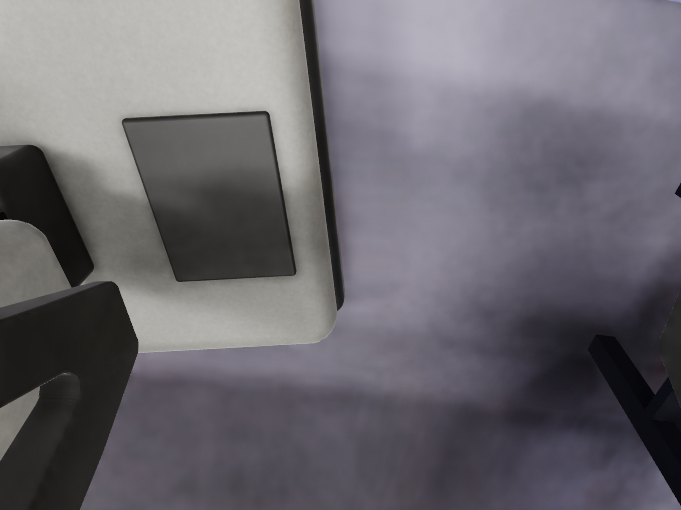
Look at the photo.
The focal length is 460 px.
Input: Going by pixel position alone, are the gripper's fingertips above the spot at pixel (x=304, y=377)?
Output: Yes.
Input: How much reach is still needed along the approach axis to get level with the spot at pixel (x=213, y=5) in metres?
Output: 0.420
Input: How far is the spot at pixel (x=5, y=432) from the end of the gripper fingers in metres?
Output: 0.317
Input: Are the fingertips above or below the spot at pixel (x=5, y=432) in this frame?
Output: Above.
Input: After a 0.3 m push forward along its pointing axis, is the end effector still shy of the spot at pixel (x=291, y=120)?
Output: Yes.
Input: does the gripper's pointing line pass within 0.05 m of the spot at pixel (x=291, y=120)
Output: No.
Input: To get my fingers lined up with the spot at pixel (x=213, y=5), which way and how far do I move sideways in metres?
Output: left: 0.157
